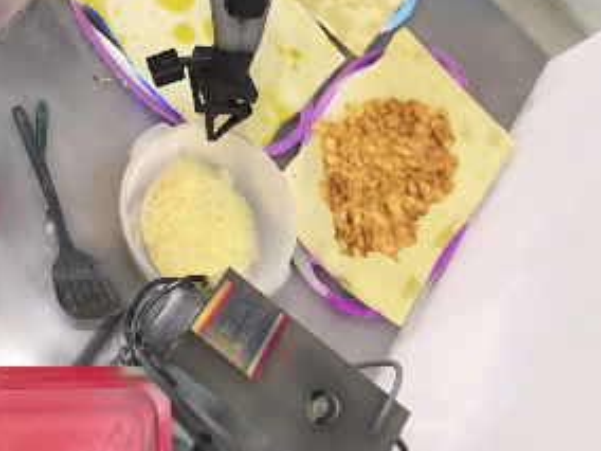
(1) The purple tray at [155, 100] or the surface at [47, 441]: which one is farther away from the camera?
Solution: Of the pair the purple tray at [155, 100] and the surface at [47, 441], the one farther out is the purple tray at [155, 100].
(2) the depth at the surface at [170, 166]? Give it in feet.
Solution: In camera coordinates, the surface at [170, 166] has a depth of 4.7 ft.
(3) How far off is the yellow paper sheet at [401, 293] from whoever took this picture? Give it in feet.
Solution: The yellow paper sheet at [401, 293] has a depth from the camera of 5.2 ft.
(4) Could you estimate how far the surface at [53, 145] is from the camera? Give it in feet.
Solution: The surface at [53, 145] sits 4.6 ft from the camera.
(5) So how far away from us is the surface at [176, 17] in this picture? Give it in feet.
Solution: The surface at [176, 17] has a depth from the camera of 5.1 ft.
